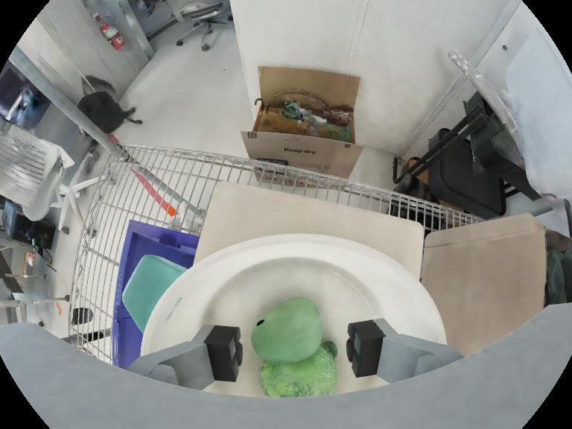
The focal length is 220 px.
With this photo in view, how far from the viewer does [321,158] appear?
869 millimetres

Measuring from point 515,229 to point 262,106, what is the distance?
88.3 centimetres

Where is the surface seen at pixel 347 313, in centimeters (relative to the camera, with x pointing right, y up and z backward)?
(3.7, -5.9, -11.9)

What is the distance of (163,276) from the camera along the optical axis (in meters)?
0.07

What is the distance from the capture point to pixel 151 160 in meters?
1.21

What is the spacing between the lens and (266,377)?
0.294 ft

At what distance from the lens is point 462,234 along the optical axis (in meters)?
0.28

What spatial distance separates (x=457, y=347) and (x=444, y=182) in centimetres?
61.7

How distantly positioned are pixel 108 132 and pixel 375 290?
1.96m

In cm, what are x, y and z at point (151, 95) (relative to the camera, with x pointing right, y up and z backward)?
(-109.8, 97.1, -137.7)

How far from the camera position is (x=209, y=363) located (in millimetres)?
62

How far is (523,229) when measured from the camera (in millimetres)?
176

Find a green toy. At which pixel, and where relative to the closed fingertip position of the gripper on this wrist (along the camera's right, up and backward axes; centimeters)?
(307,365), offset (0.7, -2.2, -0.9)

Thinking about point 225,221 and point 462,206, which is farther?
point 462,206

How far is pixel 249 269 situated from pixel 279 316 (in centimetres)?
3.6

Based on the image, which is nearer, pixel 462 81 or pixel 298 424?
pixel 298 424

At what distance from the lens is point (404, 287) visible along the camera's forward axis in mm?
76

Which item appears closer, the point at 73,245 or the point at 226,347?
the point at 226,347
